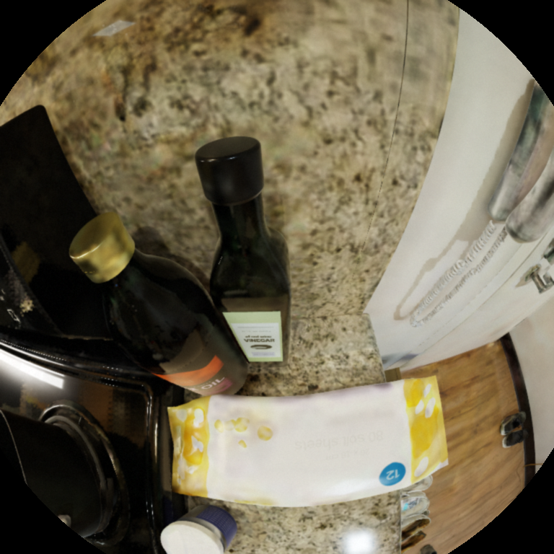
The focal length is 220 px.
From the surface at (503, 204) to the phone cord @ (459, 267) it is 4 inches.
From where the picture was taken, the surface at (402, 232) is about 8 inches away.
The phone cord @ (459, 267) lies at roughly 8 inches from the camera.
